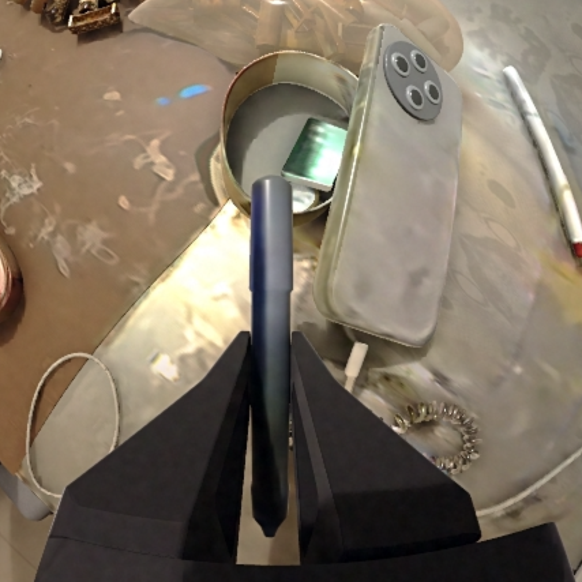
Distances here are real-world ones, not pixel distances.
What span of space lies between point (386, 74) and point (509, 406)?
189 mm

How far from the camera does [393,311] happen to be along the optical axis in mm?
165

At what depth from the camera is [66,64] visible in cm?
19.7

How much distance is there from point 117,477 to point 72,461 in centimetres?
17.8

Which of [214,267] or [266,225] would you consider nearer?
[266,225]

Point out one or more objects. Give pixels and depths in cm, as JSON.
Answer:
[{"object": "phone", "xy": [379, 282], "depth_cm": 16.0}, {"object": "blue pen", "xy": [265, 415], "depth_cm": 10.7}]

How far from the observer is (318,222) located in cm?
19.5

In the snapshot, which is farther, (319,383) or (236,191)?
(236,191)

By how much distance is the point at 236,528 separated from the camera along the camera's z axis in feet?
0.279

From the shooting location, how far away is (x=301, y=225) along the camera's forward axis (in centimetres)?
19.5

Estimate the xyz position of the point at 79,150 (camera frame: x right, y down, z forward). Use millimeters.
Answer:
(-123, -81, 191)

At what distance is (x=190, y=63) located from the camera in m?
0.199

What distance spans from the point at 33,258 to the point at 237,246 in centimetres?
11.9

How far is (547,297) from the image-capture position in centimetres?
19.8

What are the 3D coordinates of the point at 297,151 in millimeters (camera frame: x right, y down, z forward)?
(4, -69, 184)

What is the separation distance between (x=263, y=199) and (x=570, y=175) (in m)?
0.226

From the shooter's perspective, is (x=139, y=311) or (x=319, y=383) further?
(x=139, y=311)

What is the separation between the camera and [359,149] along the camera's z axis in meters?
0.152
